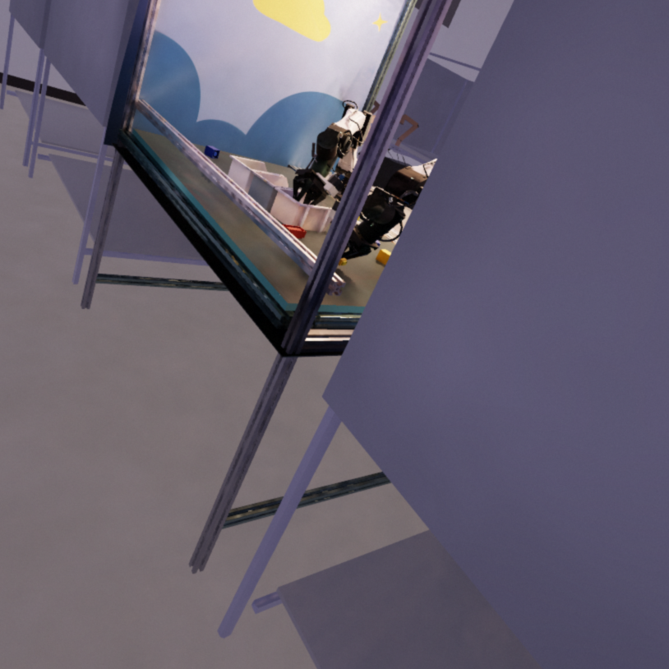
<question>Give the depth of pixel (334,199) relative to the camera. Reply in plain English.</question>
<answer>Maybe 201 cm.</answer>
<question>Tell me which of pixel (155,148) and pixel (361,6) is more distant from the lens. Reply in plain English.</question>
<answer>I think pixel (361,6).</answer>
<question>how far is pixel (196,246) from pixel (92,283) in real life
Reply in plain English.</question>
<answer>roughly 96 cm</answer>
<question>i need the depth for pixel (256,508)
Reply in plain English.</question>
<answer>Looks like 137 cm.</answer>
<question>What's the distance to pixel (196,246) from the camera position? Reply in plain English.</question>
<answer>Roughly 128 cm.</answer>
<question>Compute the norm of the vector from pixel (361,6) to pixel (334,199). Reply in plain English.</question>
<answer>Looks like 78 cm.</answer>
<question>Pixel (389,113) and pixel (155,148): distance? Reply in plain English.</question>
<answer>Roughly 106 cm in a straight line.</answer>
